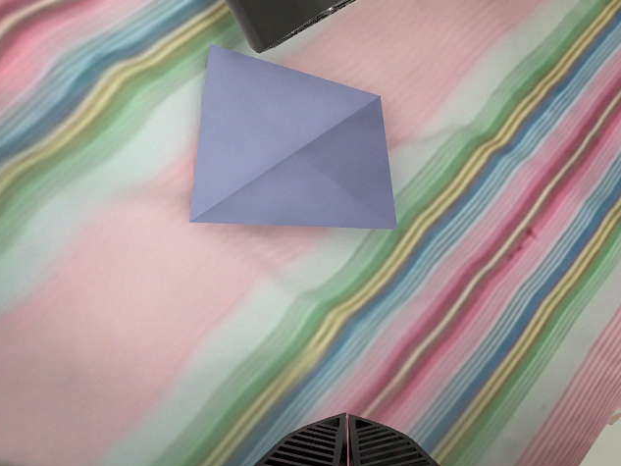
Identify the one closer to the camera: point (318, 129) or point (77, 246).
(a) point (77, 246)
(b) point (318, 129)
(a) point (77, 246)

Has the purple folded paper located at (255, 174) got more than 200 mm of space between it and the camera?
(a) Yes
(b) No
(a) Yes

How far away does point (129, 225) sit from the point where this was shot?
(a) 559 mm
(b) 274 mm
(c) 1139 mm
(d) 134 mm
(b) 274 mm

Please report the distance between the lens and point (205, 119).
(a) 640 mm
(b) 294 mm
(b) 294 mm

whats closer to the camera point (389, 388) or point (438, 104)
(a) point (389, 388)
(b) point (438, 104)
(a) point (389, 388)

